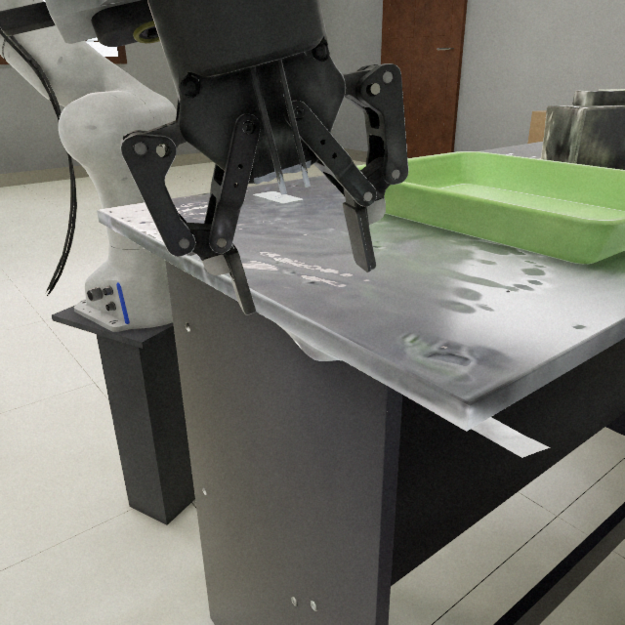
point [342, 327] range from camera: 391 millimetres
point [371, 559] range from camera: 495 millimetres
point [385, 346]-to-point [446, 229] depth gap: 253 millimetres
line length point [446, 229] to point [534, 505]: 870 millimetres
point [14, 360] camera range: 1862 millimetres
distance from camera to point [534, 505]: 1224 millimetres
